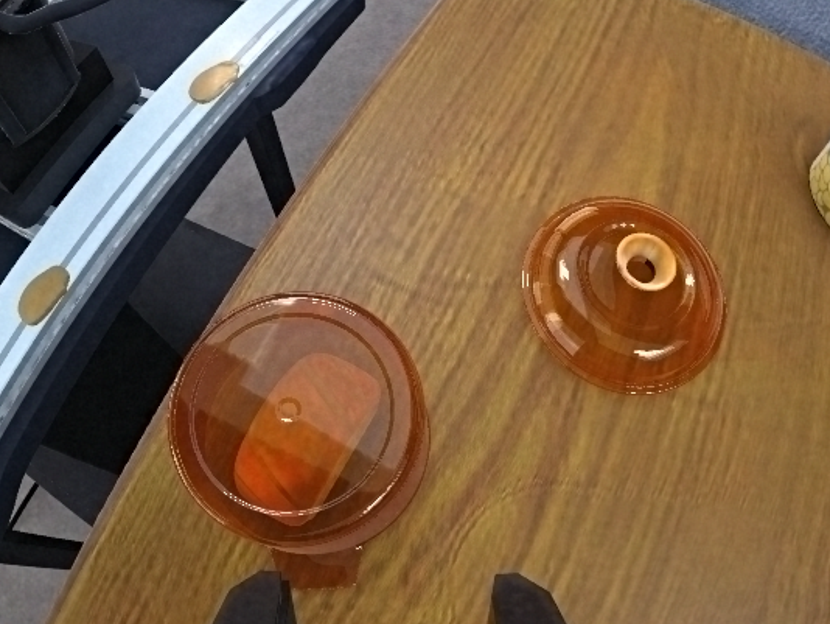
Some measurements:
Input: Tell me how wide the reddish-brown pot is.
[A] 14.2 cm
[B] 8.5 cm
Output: B
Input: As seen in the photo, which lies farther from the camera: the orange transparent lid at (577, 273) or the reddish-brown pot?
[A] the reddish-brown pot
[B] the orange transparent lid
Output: B
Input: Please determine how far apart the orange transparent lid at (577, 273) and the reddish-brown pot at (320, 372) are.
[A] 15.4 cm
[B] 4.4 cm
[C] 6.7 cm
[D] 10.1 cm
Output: D
